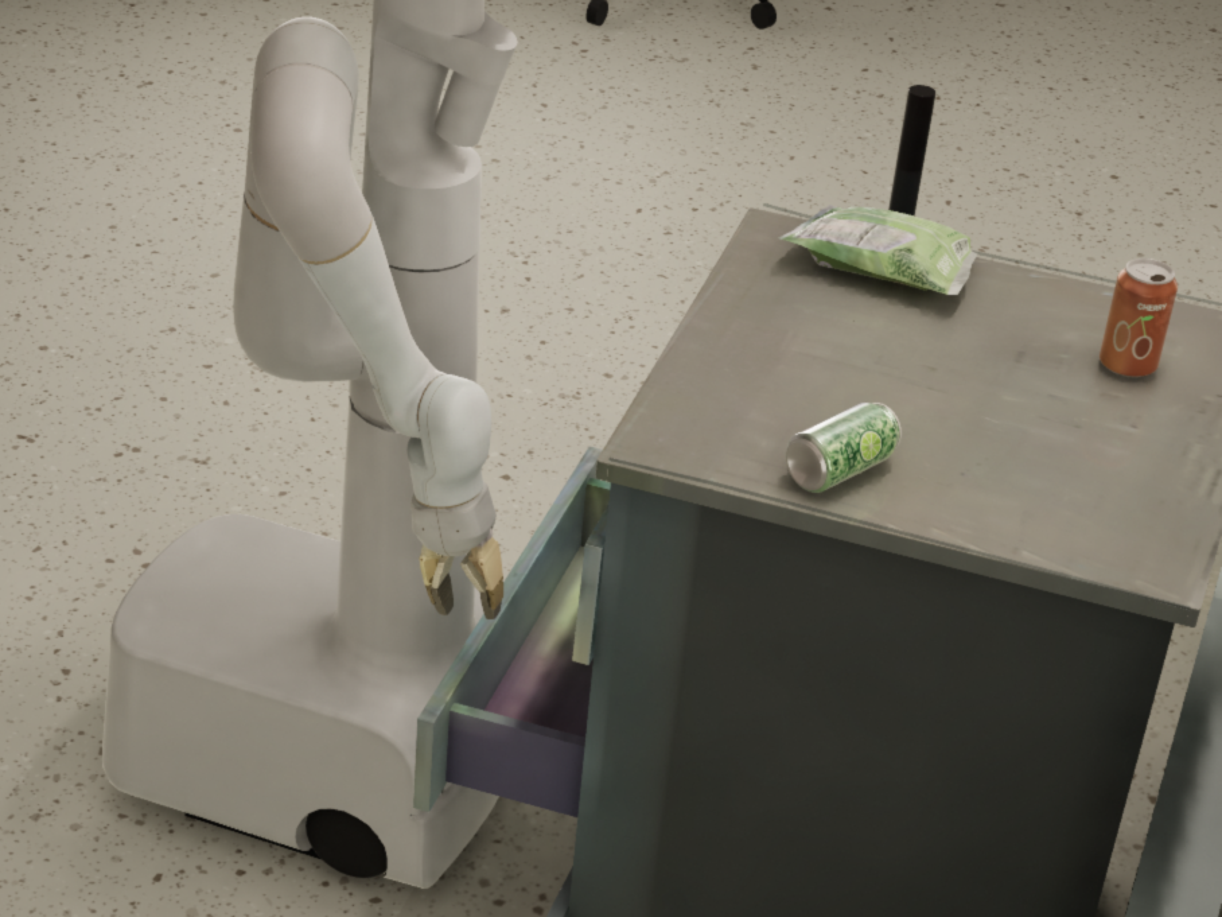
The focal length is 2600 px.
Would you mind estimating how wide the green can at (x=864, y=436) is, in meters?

The green can at (x=864, y=436) is approximately 0.06 metres in width.

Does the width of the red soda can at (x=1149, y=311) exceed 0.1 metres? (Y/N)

N

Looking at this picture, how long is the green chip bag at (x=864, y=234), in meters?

The physical length of the green chip bag at (x=864, y=234) comes to roughly 0.21 metres.

